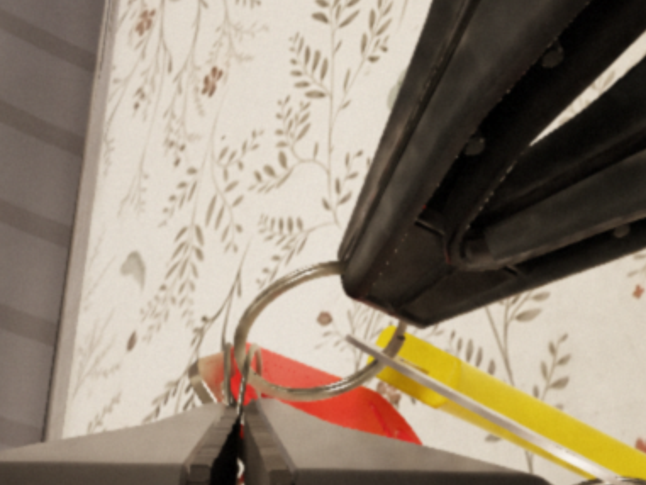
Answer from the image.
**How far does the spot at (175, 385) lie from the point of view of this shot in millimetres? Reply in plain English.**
573 mm from the camera.

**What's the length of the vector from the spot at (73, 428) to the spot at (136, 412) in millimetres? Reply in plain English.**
They're about 47 mm apart.

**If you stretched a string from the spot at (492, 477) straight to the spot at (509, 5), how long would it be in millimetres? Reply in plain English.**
Around 57 mm, point to point.

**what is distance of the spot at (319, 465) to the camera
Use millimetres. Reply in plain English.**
Estimated at 107 mm.

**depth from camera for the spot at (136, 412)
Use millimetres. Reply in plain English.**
It's roughly 587 mm from the lens.

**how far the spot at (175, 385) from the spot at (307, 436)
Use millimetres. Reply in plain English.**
Around 450 mm.

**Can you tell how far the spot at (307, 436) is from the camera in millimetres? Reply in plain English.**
That's 129 mm.

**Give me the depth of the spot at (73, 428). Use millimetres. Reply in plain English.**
I'd say 619 mm.

